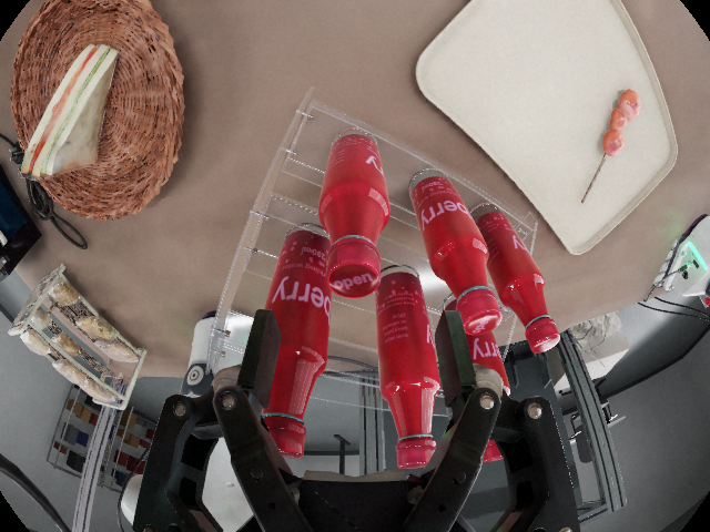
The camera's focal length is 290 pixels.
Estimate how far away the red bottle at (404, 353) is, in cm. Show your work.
Real span ≈ 4.6 cm
Edges: (378, 355), (434, 351)
Span in pixels = √((434 − 378)² + (355 − 351)²) = 56 px
Distance = focal length × real span ÷ span in pixels = 290 × 4.6 ÷ 56 = 23.8 cm
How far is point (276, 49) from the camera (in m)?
0.21
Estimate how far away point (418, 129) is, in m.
0.27
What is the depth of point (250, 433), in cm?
7.5
